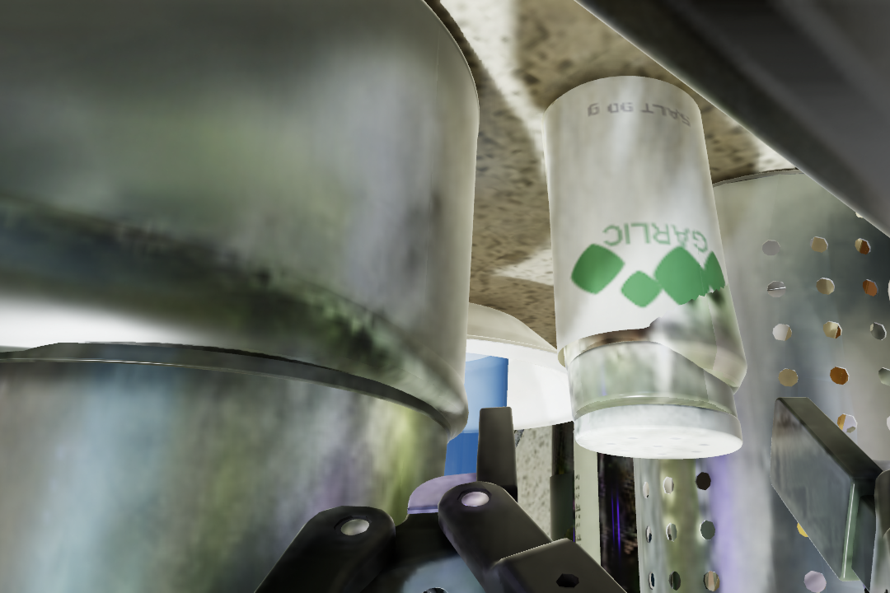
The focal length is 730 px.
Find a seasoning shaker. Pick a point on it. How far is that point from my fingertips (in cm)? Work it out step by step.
Where the fingertips would meet: at (638, 432), depth ≈ 16.9 cm
Seasoning shaker: at (611, 240), depth ≈ 18.2 cm
Ahead = object depth − fingertip depth = 18.2 − 16.9 = 1.3 cm
Right of the fingertips ≈ -0.5 cm
Down from the fingertips ≈ -4.5 cm
Straight-line distance = √(ahead² + right² + down²) = √(1.3² + (-0.5)² + (-4.5)²) = 4.7 cm
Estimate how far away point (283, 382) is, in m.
0.14
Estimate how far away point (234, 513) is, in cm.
12.9
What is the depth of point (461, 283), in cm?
18.6
